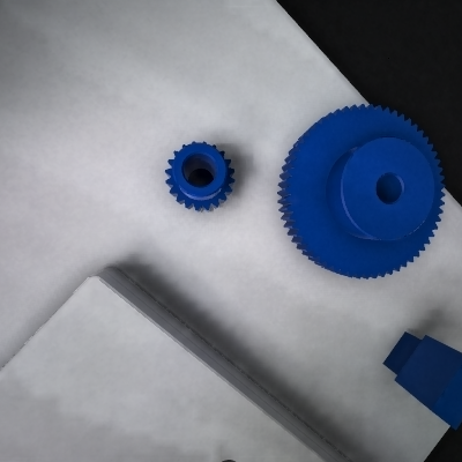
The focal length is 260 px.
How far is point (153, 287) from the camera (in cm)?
9.2
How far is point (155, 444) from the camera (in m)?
0.081
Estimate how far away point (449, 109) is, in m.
0.116
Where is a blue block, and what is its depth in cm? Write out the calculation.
Position in the image: (420, 362)
Endpoints: (416, 398), (455, 349)
Apparent span = √((455 − 416)² + (398 − 349)²) = 63 px
Actual span ≈ 2.1 cm
Depth = focal length × actual span ÷ apparent span = 260 × 2.1 ÷ 63 = 8.7 cm
